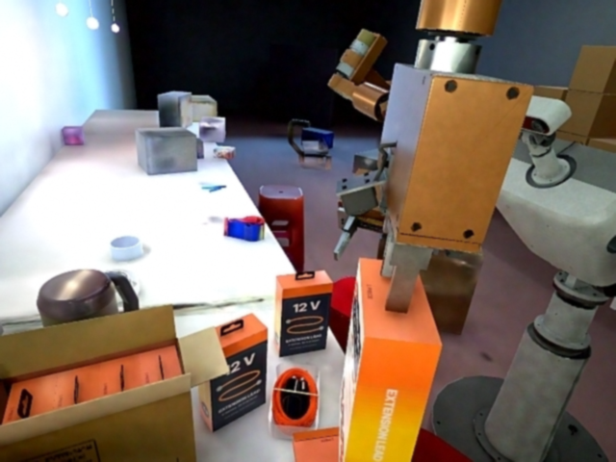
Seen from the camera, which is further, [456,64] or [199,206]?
[199,206]

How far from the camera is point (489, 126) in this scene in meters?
0.174

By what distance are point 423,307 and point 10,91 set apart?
6.334 ft

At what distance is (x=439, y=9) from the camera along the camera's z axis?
20.9 cm

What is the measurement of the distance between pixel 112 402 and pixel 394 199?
42.2 centimetres

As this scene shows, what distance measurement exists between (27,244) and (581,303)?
1.605 metres

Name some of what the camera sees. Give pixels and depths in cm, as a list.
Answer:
- orange cable coil [302,394]: 73.5 cm
- grey box [179,141]: 192.7 cm
- orange product box [310,304]: 81.7 cm

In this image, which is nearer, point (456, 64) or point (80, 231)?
point (456, 64)

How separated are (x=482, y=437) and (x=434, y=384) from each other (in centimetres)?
66.4

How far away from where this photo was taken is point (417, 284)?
1.059 ft

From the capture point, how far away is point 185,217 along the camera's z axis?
1497 millimetres

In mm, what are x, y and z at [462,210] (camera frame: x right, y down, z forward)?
(77, -10, 192)

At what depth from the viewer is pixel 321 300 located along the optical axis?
32.37 inches

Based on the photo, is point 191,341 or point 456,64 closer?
point 456,64

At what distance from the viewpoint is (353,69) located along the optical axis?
87.3cm

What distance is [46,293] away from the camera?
0.644m

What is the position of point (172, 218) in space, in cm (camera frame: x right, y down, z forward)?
(-51.5, -4.6, 147.3)

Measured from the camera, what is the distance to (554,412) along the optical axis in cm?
109.2
